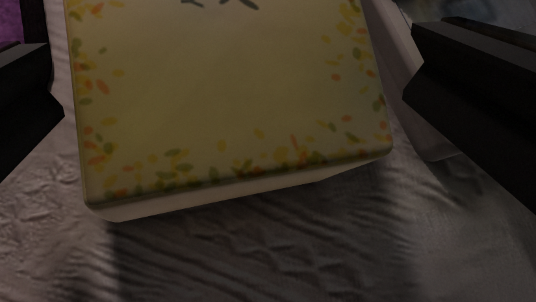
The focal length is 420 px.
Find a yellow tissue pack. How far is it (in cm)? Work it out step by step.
Location: (237, 106)
Edges: (69, 63), (368, 31)
Size in the image = √((368 − 69)² + (63 − 31)²) = 301 px
Physical size ≈ 8.4 cm
Distance = focal length × physical size ÷ size in the image = 420 × 8.4 ÷ 301 = 11.7 cm
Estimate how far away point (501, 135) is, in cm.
7.6
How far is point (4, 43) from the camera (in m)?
0.10
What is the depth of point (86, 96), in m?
0.11
